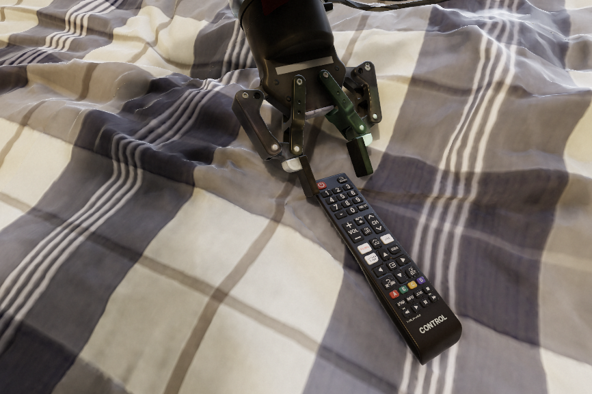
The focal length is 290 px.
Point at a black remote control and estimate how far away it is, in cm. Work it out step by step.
Pixel: (406, 283)
Edge pixels: (329, 176), (445, 350)
Span in the image = sqrt((445 - 329)**2 + (350 - 176)**2) = 209 px
Physical span ~ 16.6 cm
Distance from the camera = focal length * physical span / span in the image = 290 * 16.6 / 209 = 23.0 cm
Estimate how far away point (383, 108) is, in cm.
31.4
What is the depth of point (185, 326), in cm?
20.7
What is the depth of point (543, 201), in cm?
24.7
